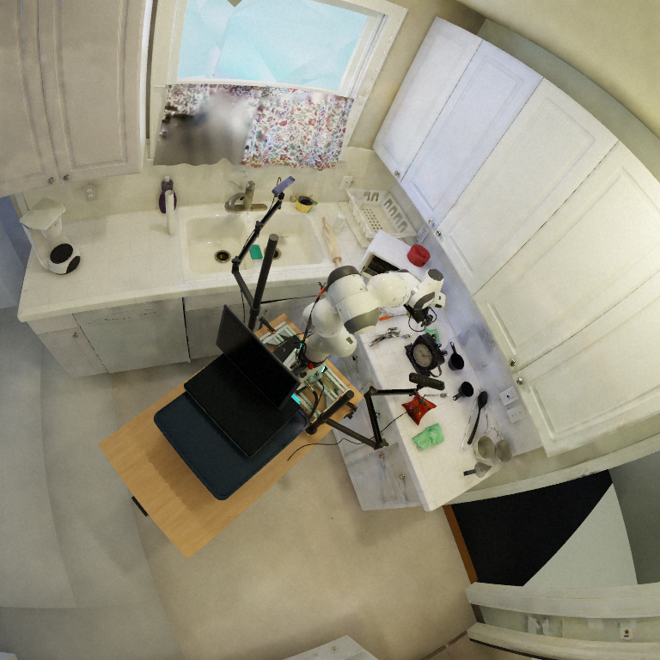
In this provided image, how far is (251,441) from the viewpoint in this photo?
3.815 feet

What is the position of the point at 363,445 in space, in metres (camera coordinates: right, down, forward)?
(0.196, 0.667, 1.861)

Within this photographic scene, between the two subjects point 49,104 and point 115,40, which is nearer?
point 115,40

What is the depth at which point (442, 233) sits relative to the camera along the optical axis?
58.53 inches

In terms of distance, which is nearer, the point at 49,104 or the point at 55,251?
the point at 49,104

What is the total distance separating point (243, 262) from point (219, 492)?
1327 millimetres

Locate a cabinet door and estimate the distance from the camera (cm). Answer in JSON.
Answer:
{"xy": [77, 85], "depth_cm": 72.0}

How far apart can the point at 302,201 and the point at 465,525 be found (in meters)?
2.700

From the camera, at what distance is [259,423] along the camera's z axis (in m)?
1.207

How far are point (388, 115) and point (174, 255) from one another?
1415 millimetres

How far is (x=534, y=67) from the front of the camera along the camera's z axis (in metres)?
1.037

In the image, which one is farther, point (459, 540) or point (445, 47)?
point (459, 540)

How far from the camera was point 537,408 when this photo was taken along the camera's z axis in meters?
1.132

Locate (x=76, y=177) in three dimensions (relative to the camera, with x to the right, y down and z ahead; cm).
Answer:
(-107.1, -64.3, 103.5)

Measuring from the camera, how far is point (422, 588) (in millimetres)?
1895

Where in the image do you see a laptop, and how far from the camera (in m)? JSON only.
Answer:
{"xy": [246, 384], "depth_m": 1.266}

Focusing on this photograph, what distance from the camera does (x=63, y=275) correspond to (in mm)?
1325

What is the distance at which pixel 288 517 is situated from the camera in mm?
1946

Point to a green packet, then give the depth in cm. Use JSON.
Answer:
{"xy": [434, 434], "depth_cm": 152.1}

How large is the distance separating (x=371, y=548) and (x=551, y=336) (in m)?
1.827
